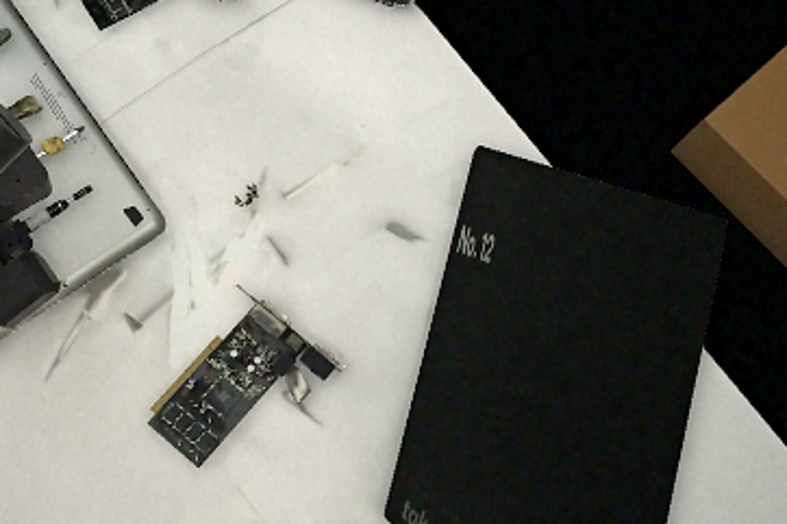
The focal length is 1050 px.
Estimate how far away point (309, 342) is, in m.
1.008
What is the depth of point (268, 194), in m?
1.053
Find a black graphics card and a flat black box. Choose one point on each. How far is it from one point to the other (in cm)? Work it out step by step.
Black graphics card: at (251, 364), depth ≈ 99.3 cm
Flat black box: at (514, 377), depth ≈ 99.7 cm
Offset across the image ≈ 25.0 cm
Depth offset = 99.7 − 99.3 = 0.4 cm
Total distance = √(offset across the image² + depth offset²) = √(25.0² + 0.4²) = 25.0 cm
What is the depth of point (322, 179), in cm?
106.1
